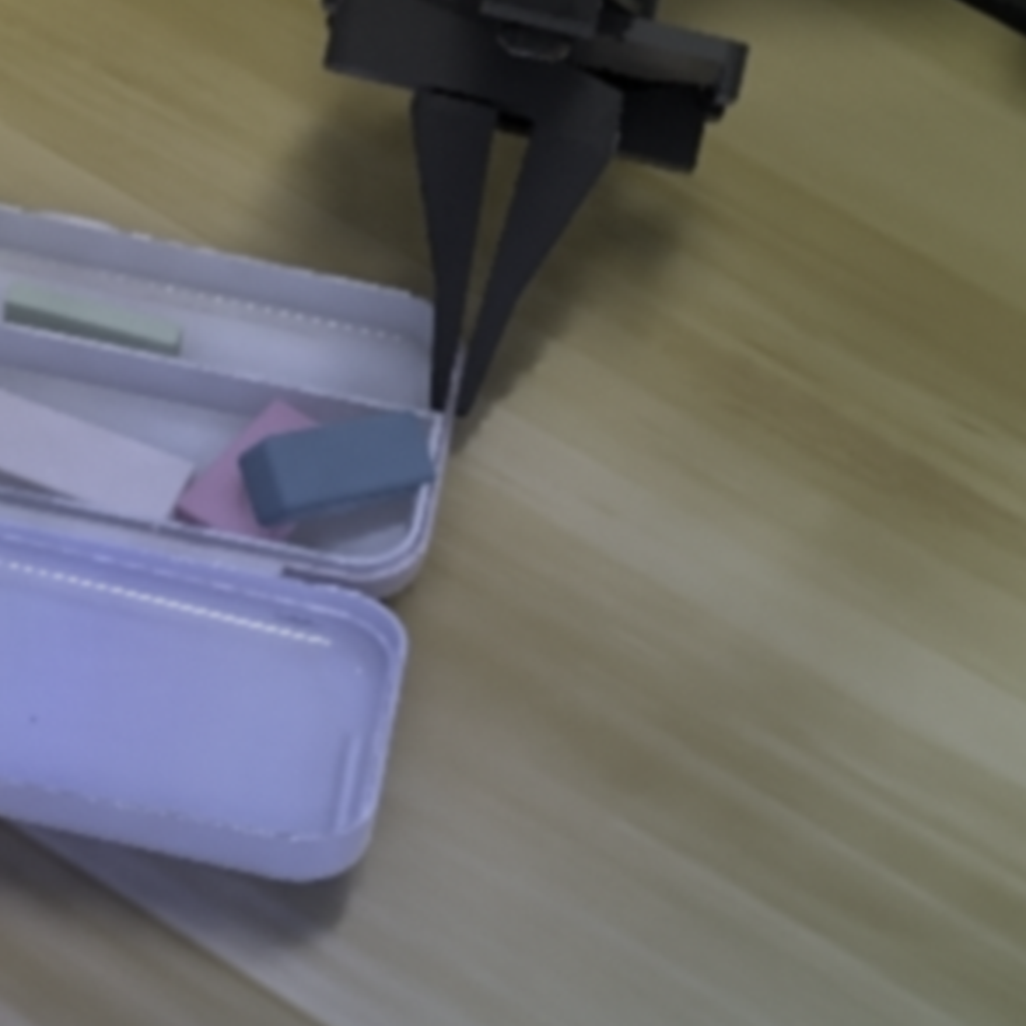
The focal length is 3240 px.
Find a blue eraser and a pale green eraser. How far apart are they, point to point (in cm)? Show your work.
Blue eraser: pixel (386, 467), depth: about 77.1 cm
Pale green eraser: pixel (33, 309), depth: about 78.3 cm
Difference in the image plane: about 9.5 cm
Depth difference = 78.3 - 77.1 = 1.2 cm
Distance = sqrt(difference in the image plane^2 + depth difference^2) = sqrt(9.5^2 + 1.2^2) = 9.6 cm
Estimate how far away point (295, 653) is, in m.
0.755
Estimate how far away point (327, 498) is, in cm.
75.8
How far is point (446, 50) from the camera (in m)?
0.767
